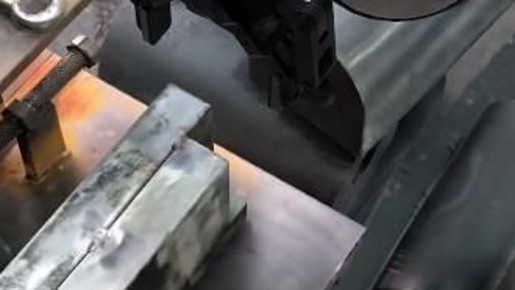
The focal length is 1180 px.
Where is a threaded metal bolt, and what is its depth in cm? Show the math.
Pixel: (78, 56)
Opposite edges: (30, 105), (94, 42)
Span in pixels = √((94 − 30)² + (105 − 42)²) = 90 px
Real span ≈ 7.2 cm
Depth = focal length × real span / span in pixels = 1180 × 7.2 / 90 = 94.4 cm
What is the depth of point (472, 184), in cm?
133.6
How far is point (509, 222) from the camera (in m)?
1.315
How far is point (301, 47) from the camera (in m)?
0.656
